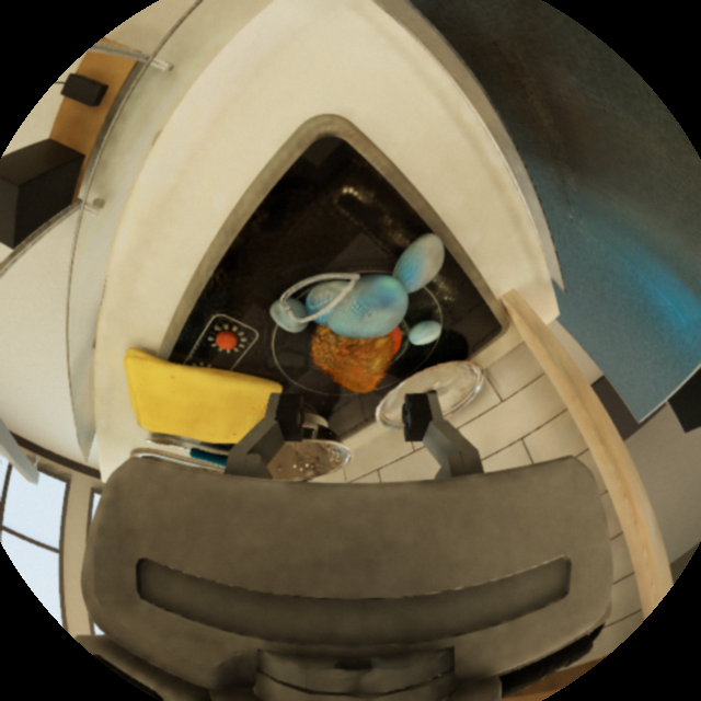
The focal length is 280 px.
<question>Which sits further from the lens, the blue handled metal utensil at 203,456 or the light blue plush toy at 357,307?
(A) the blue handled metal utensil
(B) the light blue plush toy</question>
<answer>A</answer>
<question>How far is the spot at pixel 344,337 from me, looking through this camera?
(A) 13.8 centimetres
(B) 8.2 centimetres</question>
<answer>A</answer>
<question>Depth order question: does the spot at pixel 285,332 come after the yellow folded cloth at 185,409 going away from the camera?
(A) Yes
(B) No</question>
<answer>B</answer>
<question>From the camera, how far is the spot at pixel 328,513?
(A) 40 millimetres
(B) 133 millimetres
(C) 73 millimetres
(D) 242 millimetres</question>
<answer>C</answer>
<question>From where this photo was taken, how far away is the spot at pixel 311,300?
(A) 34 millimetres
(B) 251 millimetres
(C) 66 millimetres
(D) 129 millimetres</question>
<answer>D</answer>
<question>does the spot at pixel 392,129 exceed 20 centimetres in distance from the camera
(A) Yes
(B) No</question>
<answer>B</answer>
